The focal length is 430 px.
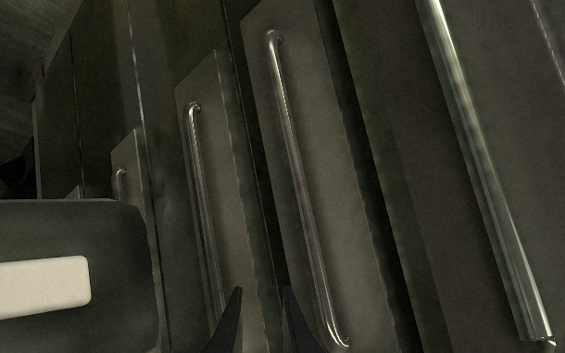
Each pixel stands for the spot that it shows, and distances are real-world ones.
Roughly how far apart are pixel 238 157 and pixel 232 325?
14.8 cm

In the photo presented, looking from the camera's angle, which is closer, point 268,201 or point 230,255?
point 268,201

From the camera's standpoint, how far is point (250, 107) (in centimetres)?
25.5

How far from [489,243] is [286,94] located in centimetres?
12.1

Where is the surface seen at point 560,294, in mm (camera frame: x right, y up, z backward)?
(80, -34, -125)

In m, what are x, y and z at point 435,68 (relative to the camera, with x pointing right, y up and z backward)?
(0.053, 0.038, -0.153)

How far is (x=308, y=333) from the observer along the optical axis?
0.124 metres

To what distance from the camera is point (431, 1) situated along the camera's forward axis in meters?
0.153

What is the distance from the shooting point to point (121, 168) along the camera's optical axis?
37.7cm

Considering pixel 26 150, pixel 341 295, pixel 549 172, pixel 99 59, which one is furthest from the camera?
pixel 26 150

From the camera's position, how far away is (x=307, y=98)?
218mm

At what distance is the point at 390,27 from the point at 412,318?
11.6 centimetres

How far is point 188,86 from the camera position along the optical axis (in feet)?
1.001

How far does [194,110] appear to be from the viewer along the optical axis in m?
0.285

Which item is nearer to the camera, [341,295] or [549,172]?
[549,172]

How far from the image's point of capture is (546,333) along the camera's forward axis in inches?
4.88

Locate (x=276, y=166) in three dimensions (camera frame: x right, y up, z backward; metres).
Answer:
(-0.003, 0.005, -0.233)

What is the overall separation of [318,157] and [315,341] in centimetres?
10.7

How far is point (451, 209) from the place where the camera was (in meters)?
0.149

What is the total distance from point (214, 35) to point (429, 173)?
18.8 centimetres

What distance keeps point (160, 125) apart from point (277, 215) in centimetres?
15.6

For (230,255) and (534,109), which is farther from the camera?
(230,255)

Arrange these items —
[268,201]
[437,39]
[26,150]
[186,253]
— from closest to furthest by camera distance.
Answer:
[437,39] → [268,201] → [186,253] → [26,150]
